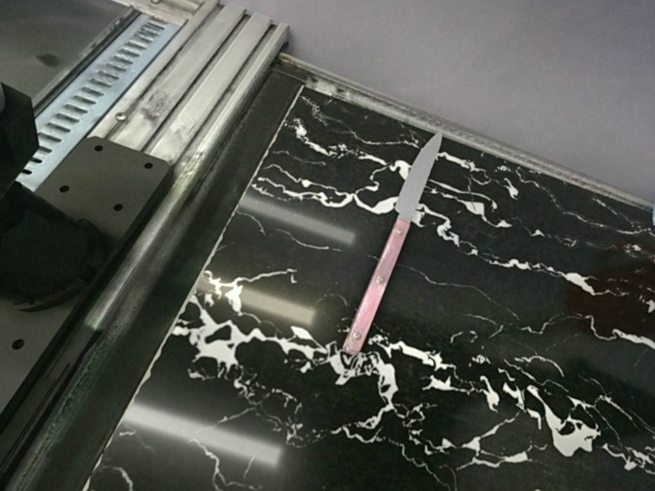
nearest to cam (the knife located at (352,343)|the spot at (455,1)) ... the knife located at (352,343)
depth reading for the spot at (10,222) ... 151 mm
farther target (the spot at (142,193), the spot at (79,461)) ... the spot at (142,193)
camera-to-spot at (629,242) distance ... 271 mm
